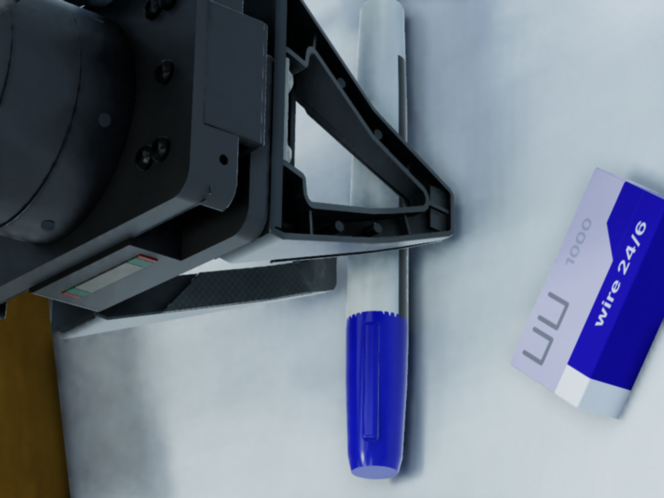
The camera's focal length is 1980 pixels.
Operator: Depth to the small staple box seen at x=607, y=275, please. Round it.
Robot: That's 45 cm.
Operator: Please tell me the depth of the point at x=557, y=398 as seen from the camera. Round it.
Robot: Depth: 47 cm.
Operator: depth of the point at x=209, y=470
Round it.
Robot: Its depth is about 58 cm.
